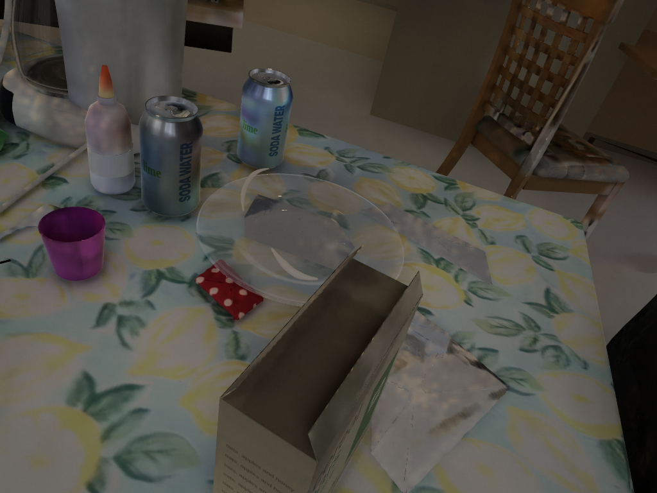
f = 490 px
Which is at less depth: point (x=492, y=463) or point (x=107, y=146)?
(1) point (x=492, y=463)
(2) point (x=107, y=146)
=> (1)
Please tell me the depth of the flat grey sheet near (x=446, y=243) as seen from the camera.
(1) 96.2 centimeters
(2) 63.2 centimeters
=> (2)
What depth would a depth sensor at the camera report for the cardboard food box near (x=290, y=399)?
(1) 23.2 centimeters
(2) 6.5 centimeters
(3) 43.7 centimeters
(4) 12.3 centimeters
=> (1)
Any idea how far the flat grey sheet near (x=446, y=243) is from the soda can near (x=172, y=177)?
(1) 34.2 centimeters
(2) 68.7 centimeters
(3) 8.4 centimeters
(4) 17.0 centimeters
=> (1)
Length of the straight line joining the chair near (x=511, y=142) and the purple cup near (x=79, y=230)?
(1) 257.1 centimeters
(2) 89.0 centimeters
(3) 151.3 centimeters
(4) 52.4 centimeters
=> (3)
